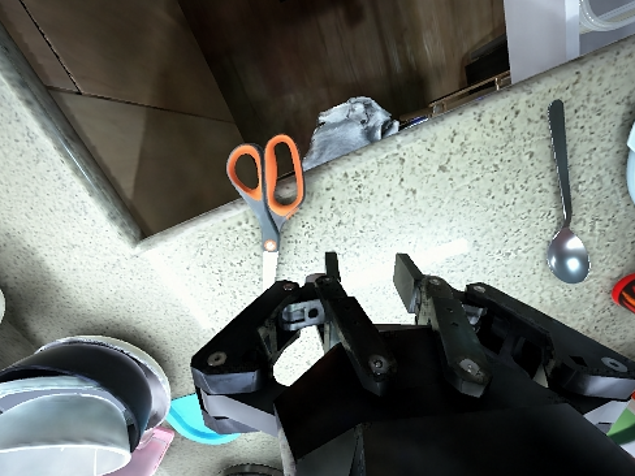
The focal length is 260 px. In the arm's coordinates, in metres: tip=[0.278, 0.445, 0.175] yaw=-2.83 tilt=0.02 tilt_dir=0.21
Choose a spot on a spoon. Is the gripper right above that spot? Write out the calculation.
Spoon: pixel (571, 271)
Where the gripper would land: (349, 217)
Error right in the image: about 0.246 m
Error up in the image: about -0.054 m
Image right, in the arm's axes = (cos(yaw), sin(yaw)) = (cos(-2.83), sin(-2.83)) = (-0.952, -0.307)
Image up, in the arm's axes = (-sin(yaw), cos(yaw)) = (0.307, -0.952)
Move = error right * image right + error up * image up = 0.246 * (-0.952, -0.307) + (-0.054) * (0.307, -0.952) = (-0.251, -0.024) m
Target = tip + move = (0.278, 0.445) + (-0.251, -0.024) = (0.027, 0.421) m
Length of the move = sqrt((-0.251)^2 + (-0.024)^2) = 0.252 m
Lined up (within 0.02 m)? 0.252 >= 0.02, so no
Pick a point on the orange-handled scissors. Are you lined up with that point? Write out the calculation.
Orange-handled scissors: pixel (273, 212)
Where the gripper would land: (349, 217)
Error right in the image: about -0.078 m
Error up in the image: about 0.007 m
Image right, in the arm's axes = (cos(yaw), sin(yaw)) = (cos(-2.83), sin(-2.83)) = (-0.952, -0.307)
Image up, in the arm's axes = (-sin(yaw), cos(yaw)) = (0.307, -0.952)
Move = error right * image right + error up * image up = -0.078 * (-0.952, -0.307) + 0.007 * (0.307, -0.952) = (0.076, 0.017) m
Target = tip + move = (0.278, 0.445) + (0.076, 0.017) = (0.354, 0.462) m
Length of the move = sqrt(0.076^2 + 0.017^2) = 0.078 m
Lined up (within 0.02 m)? 0.078 >= 0.02, so no
